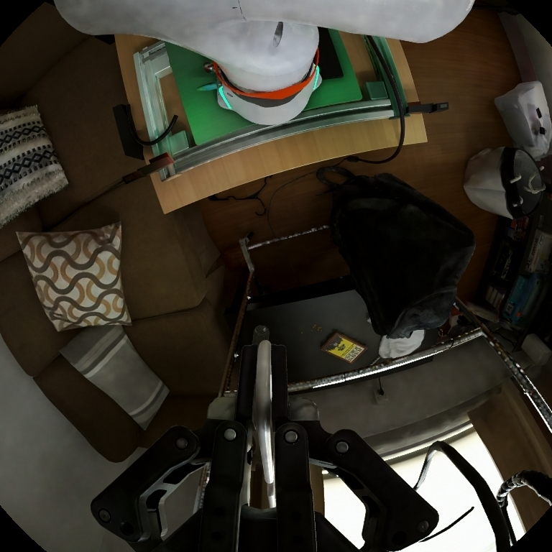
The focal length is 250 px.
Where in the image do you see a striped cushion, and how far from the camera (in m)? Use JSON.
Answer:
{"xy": [121, 379], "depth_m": 0.949}

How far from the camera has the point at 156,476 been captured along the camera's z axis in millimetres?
61

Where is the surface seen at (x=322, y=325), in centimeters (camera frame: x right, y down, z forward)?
(18.6, 20.0, 96.7)

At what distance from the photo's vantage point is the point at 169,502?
95.3 centimetres

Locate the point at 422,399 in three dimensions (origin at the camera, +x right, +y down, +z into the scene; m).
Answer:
(0.907, 0.769, 1.213)

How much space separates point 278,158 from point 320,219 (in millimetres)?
810

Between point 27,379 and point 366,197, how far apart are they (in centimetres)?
197.9

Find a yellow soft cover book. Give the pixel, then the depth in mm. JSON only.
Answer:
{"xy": [353, 351], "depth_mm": 1003}

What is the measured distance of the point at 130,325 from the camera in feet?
3.27

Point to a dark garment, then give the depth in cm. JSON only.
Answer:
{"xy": [410, 252], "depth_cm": 67.7}

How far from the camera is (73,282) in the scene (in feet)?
2.19

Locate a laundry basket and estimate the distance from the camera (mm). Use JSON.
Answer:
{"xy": [502, 192], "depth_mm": 781}

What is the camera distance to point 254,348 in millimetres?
110

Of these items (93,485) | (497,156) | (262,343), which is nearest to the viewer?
(262,343)

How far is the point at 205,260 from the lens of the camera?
45.93 inches

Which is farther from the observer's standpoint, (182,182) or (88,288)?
(88,288)

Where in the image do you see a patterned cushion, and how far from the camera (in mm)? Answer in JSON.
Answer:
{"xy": [88, 289], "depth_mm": 712}

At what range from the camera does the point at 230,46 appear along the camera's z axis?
0.414 ft

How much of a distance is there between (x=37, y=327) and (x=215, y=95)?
1.15 meters

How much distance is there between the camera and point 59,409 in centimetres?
78.2

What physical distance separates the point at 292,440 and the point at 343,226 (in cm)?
106.1

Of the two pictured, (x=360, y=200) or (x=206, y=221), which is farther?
(x=206, y=221)

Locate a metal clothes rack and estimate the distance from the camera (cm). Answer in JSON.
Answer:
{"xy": [487, 333], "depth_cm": 44.5}
